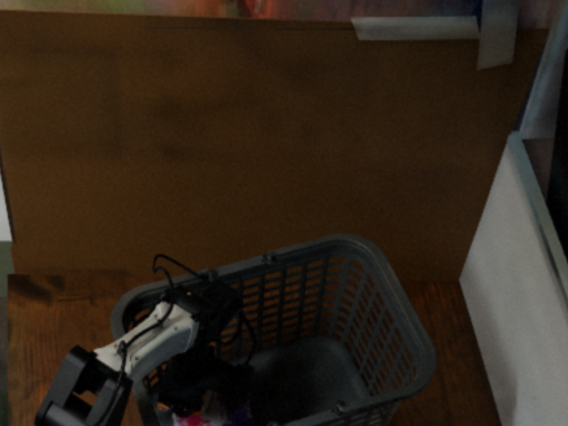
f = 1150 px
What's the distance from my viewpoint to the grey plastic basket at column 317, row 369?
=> 1.96 metres
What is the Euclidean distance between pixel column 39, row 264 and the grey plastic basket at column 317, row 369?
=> 0.53 metres
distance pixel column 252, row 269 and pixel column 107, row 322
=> 0.37 metres
